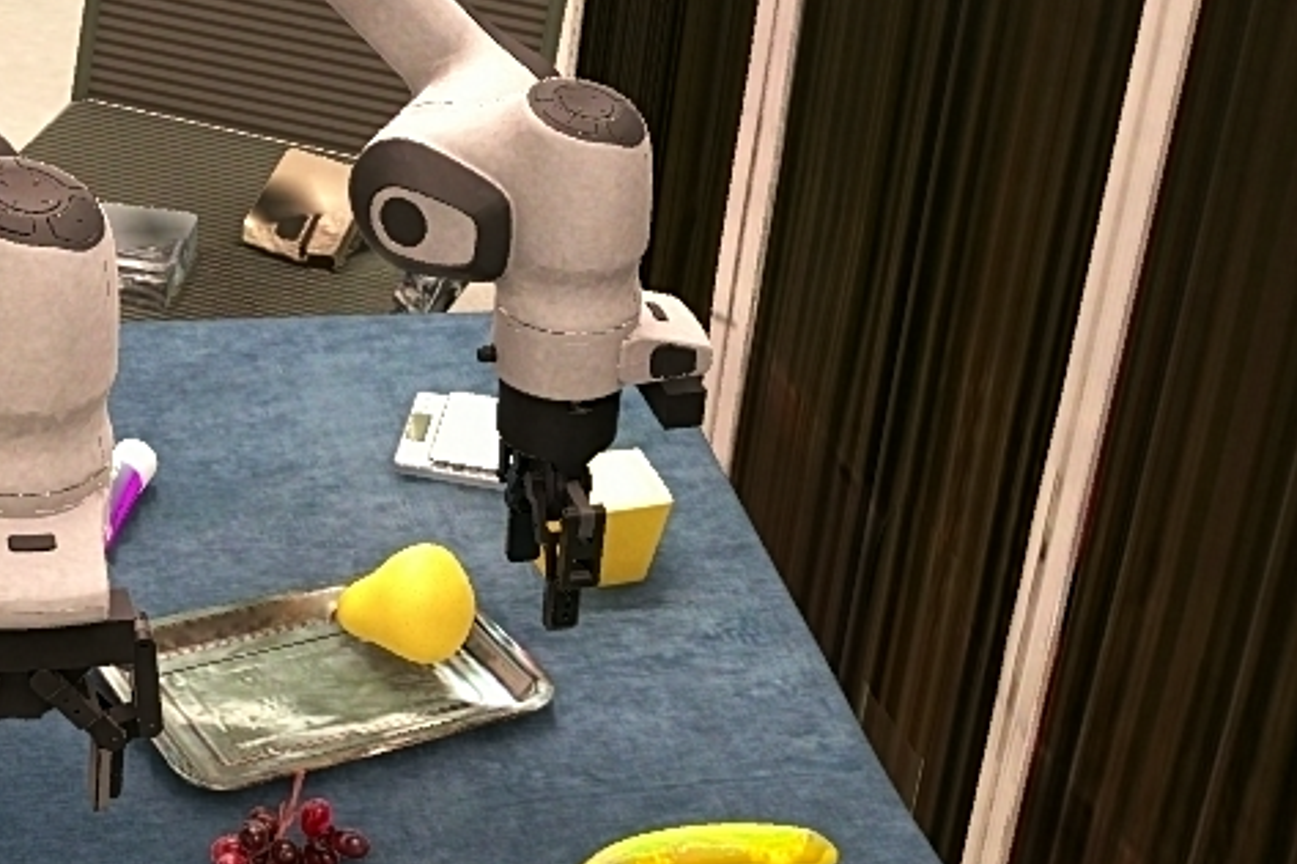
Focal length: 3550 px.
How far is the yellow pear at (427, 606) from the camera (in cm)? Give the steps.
Physical span ≈ 7.7 cm
Edge pixels: (367, 576), (471, 628)
Span in the image = √((471 - 367)² + (628 - 576)²) = 116 px
Distance from the camera = focal length × physical span / span in the image = 3550 × 7.7 / 116 = 235.6 cm
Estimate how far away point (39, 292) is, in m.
1.528
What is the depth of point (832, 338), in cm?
276.9
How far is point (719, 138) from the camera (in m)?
2.919
